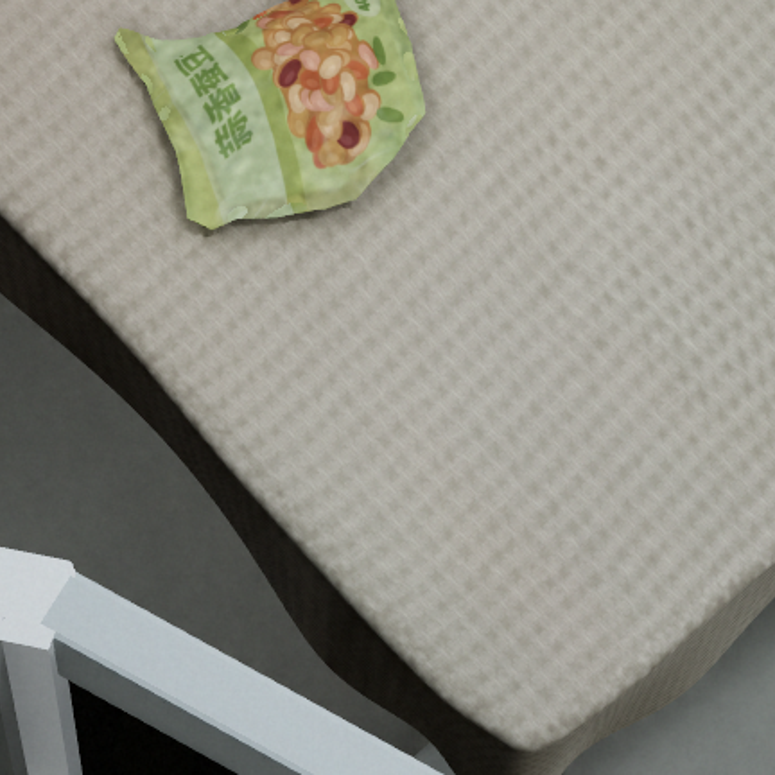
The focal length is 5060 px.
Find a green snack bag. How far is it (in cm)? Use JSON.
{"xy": [330, 101], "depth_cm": 205.7}
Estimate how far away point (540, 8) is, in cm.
209.4
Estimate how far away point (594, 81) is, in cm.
208.5
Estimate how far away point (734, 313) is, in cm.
205.7
